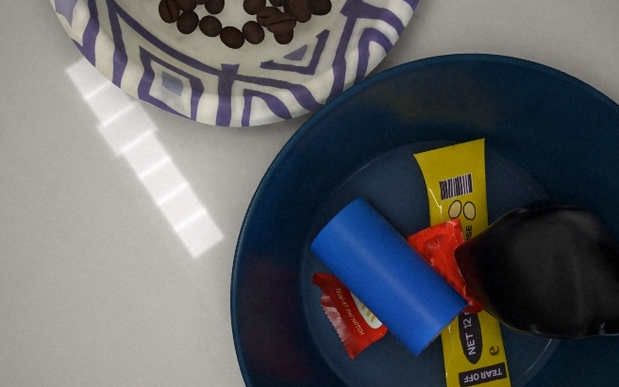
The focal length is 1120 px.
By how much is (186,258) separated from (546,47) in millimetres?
176

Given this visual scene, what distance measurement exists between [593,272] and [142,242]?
0.181 m

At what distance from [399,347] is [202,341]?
0.083 meters

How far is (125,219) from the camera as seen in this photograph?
1.521 feet

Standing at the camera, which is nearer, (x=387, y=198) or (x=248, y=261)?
(x=248, y=261)

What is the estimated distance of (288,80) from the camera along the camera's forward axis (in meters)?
0.438

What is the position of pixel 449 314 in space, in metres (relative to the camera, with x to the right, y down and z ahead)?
(0.053, 0.046, 0.424)

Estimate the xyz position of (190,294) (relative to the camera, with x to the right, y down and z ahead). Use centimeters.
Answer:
(-5.0, 4.2, 46.7)

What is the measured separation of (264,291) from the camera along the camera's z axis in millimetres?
426

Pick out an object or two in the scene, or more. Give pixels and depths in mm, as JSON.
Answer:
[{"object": "blue cylinder", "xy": [377, 266], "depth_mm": 429}, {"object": "coffee bean", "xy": [317, 5], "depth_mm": 457}]

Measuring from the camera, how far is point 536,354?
0.475 meters

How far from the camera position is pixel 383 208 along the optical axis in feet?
1.536

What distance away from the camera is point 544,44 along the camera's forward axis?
0.475 m

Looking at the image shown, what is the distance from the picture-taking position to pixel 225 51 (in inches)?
18.19

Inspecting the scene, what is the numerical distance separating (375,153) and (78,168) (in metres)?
0.122

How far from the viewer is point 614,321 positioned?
414 mm

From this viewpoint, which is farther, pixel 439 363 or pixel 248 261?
pixel 439 363
